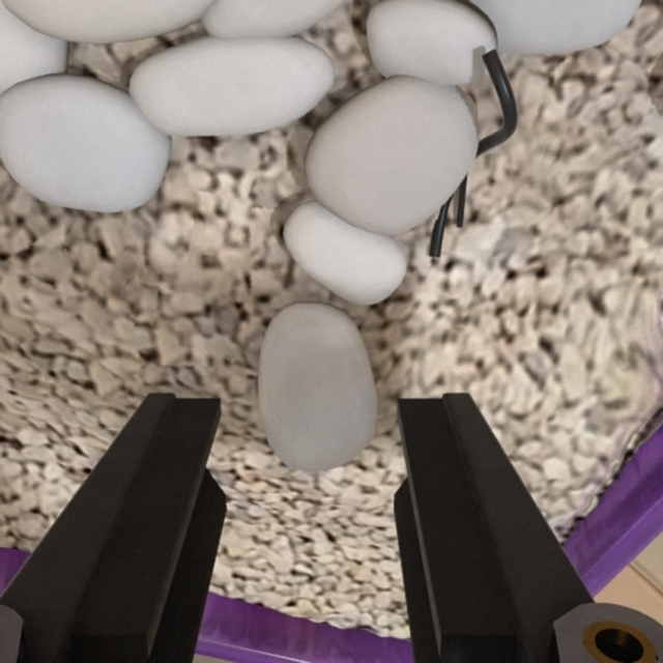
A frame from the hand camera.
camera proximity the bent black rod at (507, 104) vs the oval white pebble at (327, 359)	The bent black rod.
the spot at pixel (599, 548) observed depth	16.2 cm.
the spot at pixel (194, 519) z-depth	11.6 cm.
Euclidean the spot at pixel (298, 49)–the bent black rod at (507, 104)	3.2 cm.
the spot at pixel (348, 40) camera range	12.1 cm.
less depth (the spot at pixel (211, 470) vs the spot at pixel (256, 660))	The spot at pixel (211, 470).
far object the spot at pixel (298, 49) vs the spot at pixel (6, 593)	The spot at pixel (298, 49).
